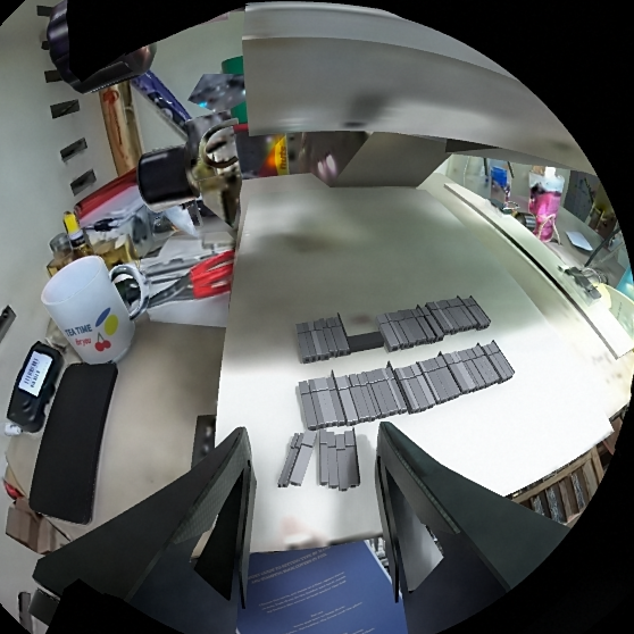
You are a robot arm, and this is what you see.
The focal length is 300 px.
<question>I'd like the distance from the camera to the black phone at (90, 398). Use millimetres.</question>
<answer>roughly 225mm</answer>
<question>I'd like the distance from the camera to the white mug at (105, 322). Use millimetres.</question>
<answer>roughly 246mm</answer>
<question>I'd like the distance from the camera to the red-handled pliers at (167, 295). Use millimetres.</question>
<answer>roughly 337mm</answer>
<question>I'd like the distance from the camera to the grey rectangular block at (341, 451). Use millimetres.</question>
<answer>roughly 106mm</answer>
<question>I'd like the distance from the camera to the spot at pixel (251, 436). Use millimetres.</question>
<answer>roughly 116mm</answer>
<question>I'd like the distance from the camera to the spot at pixel (356, 377). Use millimetres.</question>
<answer>roughly 130mm</answer>
